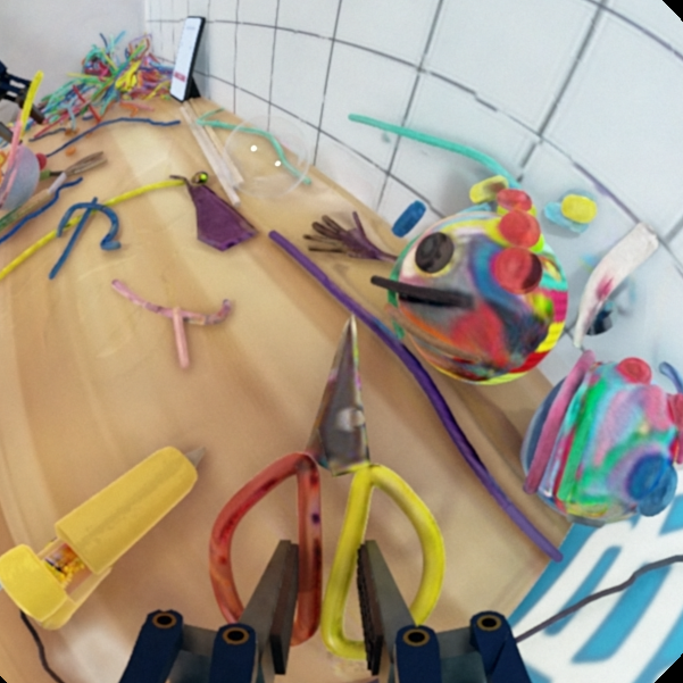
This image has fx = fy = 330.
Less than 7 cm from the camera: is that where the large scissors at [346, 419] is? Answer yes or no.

No

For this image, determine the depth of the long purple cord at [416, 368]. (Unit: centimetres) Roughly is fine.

21 cm

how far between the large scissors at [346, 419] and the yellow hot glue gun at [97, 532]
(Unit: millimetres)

117 mm

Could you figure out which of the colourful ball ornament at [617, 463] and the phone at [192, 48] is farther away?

The phone

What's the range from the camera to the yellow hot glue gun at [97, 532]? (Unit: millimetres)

84 mm

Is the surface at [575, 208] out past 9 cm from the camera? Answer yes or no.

Yes

